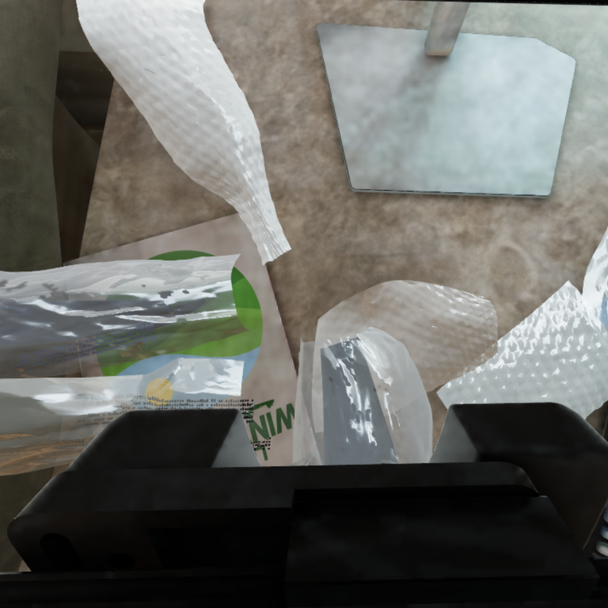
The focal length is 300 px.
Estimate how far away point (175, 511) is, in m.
0.032
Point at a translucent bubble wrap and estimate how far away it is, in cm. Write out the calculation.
Location: (135, 32)
Edge pixels: (159, 141), (238, 85)
Size in pixels = √((238 − 159)² + (141 − 85)²) = 97 px
Physical size ≈ 7.7 cm
Depth = focal length × physical size ÷ size in pixels = 300 × 7.7 ÷ 97 = 23.8 cm
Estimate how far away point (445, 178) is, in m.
0.257
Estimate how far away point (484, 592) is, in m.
0.029
